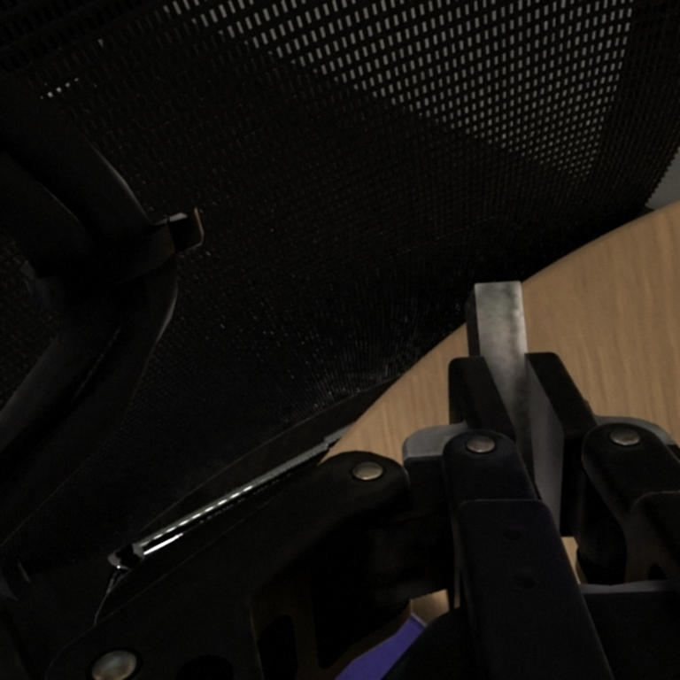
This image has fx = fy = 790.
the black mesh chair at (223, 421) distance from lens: 481 millimeters.
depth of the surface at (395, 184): 335 millimeters.
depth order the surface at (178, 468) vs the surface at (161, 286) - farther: The surface at (178, 468).
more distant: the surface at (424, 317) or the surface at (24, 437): The surface at (424, 317).
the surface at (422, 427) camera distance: 377 millimeters.
